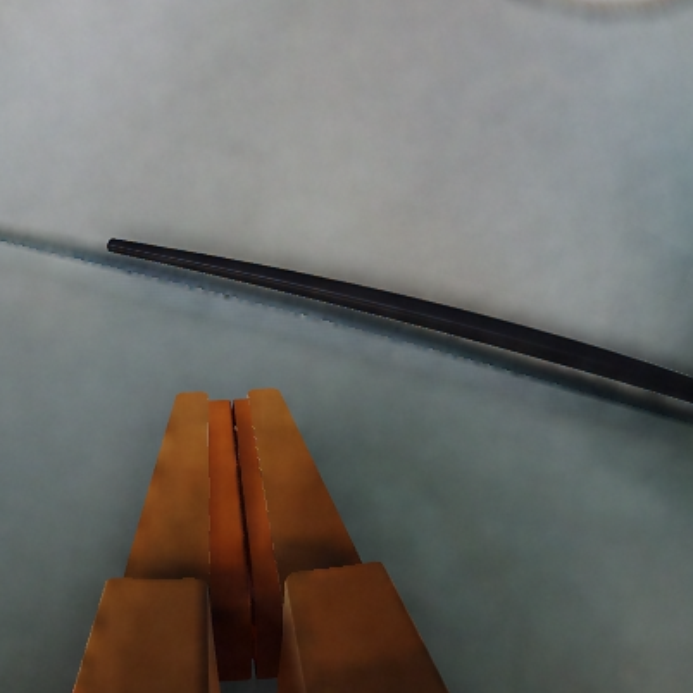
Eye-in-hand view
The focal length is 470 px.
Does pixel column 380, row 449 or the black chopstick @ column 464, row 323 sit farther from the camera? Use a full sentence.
Between pixel column 380, row 449 and the black chopstick @ column 464, row 323, the object deeper in the scene is the black chopstick @ column 464, row 323.
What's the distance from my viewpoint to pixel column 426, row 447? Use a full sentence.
Measured from the camera, pixel column 426, row 447 is 4.3 in away.
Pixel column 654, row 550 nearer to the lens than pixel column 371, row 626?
no
